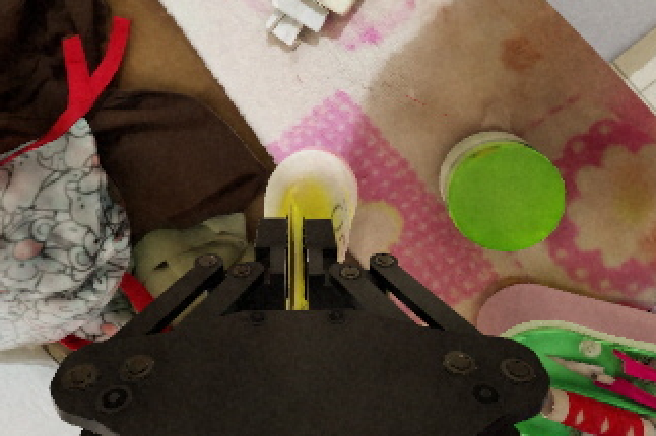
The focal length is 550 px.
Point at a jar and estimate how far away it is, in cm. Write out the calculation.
Position in the image: (525, 187)
Endpoints: (455, 146), (546, 237)
Size in the image = √((546 − 455)² + (237 − 146)²) = 129 px
True size ≈ 7.5 cm
Distance from the camera = focal length × true size / size in the image = 550 × 7.5 / 129 = 32.0 cm
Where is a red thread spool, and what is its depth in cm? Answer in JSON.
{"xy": [632, 424], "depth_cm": 30.0}
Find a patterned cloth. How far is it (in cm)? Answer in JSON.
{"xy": [55, 228], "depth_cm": 36.3}
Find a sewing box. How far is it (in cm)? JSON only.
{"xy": [594, 321], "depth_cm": 32.8}
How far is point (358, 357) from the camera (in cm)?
10.4
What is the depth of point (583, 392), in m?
0.32
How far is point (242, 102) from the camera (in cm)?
38.7
